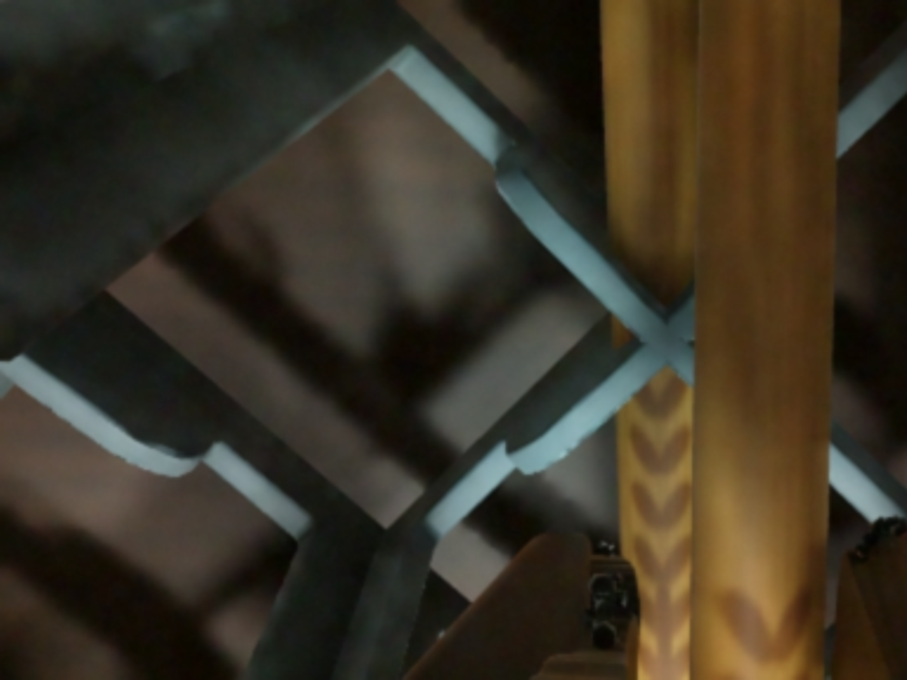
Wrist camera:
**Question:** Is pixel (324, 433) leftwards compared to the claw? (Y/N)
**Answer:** Y.

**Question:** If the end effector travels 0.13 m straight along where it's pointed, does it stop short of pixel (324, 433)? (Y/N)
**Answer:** N.

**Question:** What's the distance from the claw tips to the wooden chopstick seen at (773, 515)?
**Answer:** Approx. 0.007 m.

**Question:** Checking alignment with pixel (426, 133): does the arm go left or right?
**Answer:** Left.

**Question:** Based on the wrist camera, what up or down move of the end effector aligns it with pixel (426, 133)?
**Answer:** 0.006 m up.

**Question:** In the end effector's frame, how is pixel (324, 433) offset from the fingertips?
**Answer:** 0.036 m left, 0.024 m down, 0.064 m forward.

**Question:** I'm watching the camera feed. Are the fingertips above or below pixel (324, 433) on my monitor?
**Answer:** Below.

